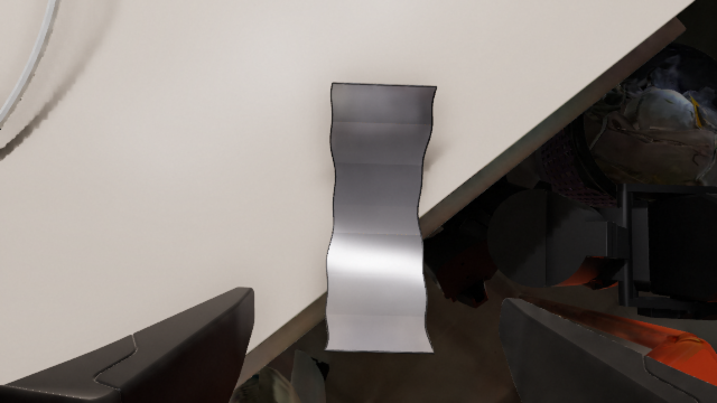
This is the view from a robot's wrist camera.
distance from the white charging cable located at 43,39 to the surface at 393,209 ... 0.121 m.
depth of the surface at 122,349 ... 0.065 m.
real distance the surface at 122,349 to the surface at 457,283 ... 0.305 m.
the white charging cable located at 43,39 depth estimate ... 0.127 m.
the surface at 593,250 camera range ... 0.218 m.
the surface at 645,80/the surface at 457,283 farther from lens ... The surface at 645,80.
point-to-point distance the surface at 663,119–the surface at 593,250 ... 0.578 m.
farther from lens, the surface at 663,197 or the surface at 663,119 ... The surface at 663,119.
